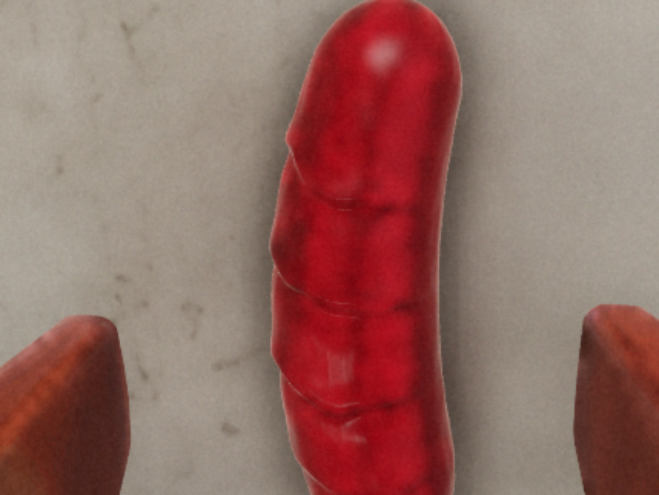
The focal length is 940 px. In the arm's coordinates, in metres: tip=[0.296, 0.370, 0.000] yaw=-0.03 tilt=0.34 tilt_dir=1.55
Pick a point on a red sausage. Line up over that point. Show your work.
Red sausage: pixel (363, 357)
Spot straight below the gripper: (355, 336)
Offset right in the picture ≈ 0.001 m
Offset up in the picture ≈ -0.003 m
Picture right, in the arm's axes = (cos(yaw), sin(yaw)) = (cos(-0.03), sin(-0.03)) = (1.000, -0.030)
Picture up, in the arm's axes = (-sin(yaw), cos(yaw)) = (0.030, 1.000)
Move = offset right · picture right + offset up · picture up = 0.001 · (1.000, -0.030) + (-0.003) · (0.030, 1.000) = (0.001, -0.003) m
Goal = tip + move = (0.296, 0.370) + (0.001, -0.003) = (0.297, 0.367) m
Length of the move = √(0.001² + (-0.003)²) = 0.003 m
Lined up before moving (within 0.02 m)? 0.003 < 0.02, so yes
